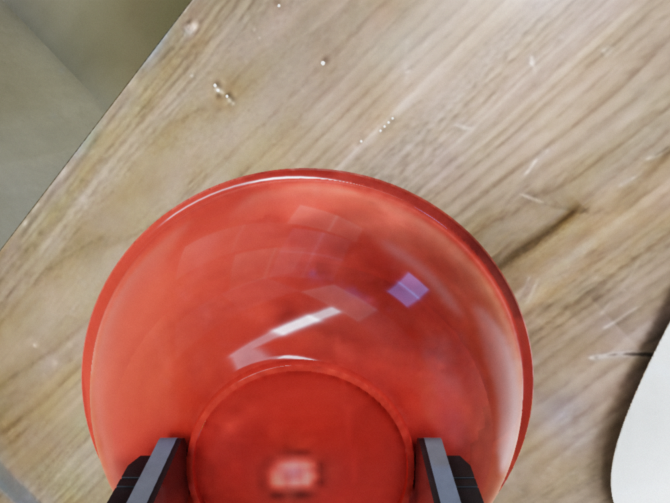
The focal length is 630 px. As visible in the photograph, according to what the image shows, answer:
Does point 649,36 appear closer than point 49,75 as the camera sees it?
Yes

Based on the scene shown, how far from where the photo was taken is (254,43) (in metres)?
0.307

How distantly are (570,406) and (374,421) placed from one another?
178mm

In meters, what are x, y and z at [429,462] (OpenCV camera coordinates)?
(0.025, 0.057, 0.169)

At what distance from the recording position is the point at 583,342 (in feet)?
1.017

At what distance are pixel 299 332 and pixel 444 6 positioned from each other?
0.177m

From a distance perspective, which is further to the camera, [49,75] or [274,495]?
[49,75]

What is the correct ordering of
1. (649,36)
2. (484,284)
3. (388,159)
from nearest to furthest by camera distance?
(484,284) < (649,36) < (388,159)

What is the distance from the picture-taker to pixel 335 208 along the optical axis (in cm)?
20.0

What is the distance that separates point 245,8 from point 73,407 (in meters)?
0.271

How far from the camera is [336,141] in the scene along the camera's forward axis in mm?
311

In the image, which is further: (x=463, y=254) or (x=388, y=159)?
(x=388, y=159)

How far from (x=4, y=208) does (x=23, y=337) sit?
24.06 inches

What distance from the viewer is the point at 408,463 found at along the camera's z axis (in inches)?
7.22

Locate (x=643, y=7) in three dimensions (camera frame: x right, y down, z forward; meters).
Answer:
(0.129, -0.102, 0.262)

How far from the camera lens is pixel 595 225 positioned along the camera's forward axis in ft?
0.959

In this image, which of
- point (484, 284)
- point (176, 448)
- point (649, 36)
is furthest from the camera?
point (649, 36)

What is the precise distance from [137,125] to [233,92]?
0.059 metres

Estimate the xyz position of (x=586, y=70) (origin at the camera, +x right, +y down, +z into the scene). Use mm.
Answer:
(110, -79, 274)

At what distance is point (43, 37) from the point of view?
4.235 ft

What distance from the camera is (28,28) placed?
1.292 metres

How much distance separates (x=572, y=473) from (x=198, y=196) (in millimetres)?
248

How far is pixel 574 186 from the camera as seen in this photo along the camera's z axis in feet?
0.950
